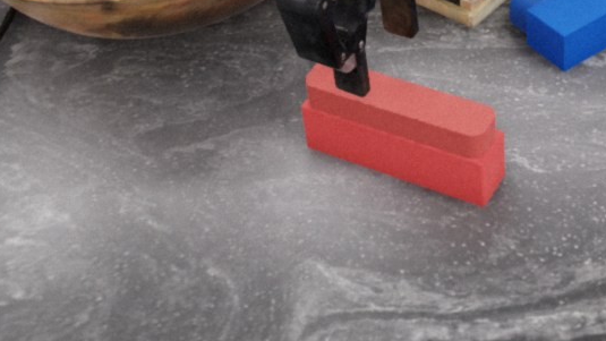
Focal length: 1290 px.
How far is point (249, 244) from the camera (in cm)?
81.2
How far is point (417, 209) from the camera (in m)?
0.809
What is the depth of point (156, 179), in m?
0.869
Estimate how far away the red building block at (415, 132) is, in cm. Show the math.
True size ~ 13.0 cm
Edges: (308, 95), (505, 163)
Apparent size = sqrt((505 - 308)**2 + (163 - 95)**2) = 208 px
Depth = focal length * true size / apparent size = 1290 * 13.0 / 208 = 80.6 cm
